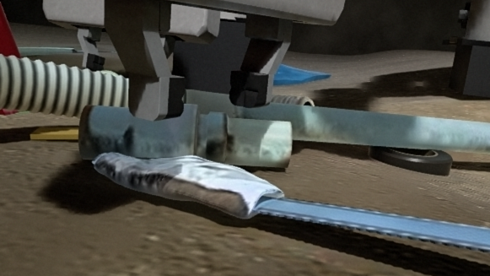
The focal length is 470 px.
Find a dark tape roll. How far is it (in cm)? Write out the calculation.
Pixel: (429, 158)
Endpoints: (368, 151), (451, 165)
Size in pixels = sqrt((451 - 368)**2 + (165 - 151)**2) = 84 px
Real size ~ 6.9 cm
Depth = focal length * real size / size in pixels = 470 * 6.9 / 84 = 38.6 cm
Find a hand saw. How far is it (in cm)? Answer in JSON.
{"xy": [244, 197], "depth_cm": 20.9}
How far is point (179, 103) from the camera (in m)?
0.193
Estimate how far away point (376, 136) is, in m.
0.395
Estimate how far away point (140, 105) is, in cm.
18.9
